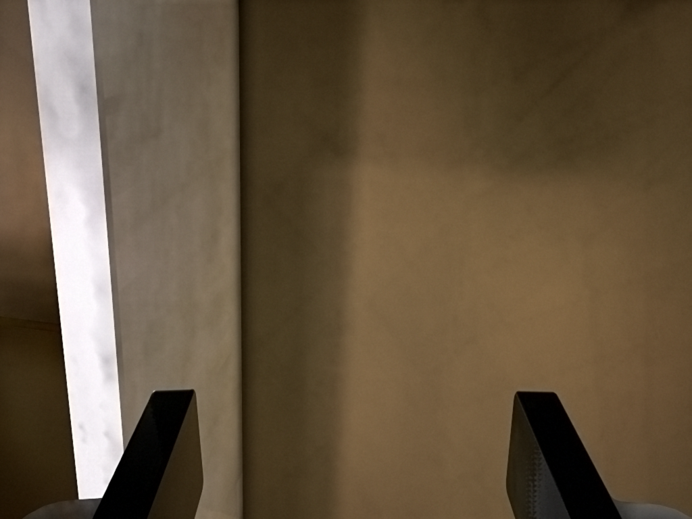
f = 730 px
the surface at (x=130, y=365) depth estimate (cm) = 25.1
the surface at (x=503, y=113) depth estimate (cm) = 33.2
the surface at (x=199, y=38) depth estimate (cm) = 28.8
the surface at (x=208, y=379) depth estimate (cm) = 34.2
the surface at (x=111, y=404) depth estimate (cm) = 24.6
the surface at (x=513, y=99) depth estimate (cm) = 32.9
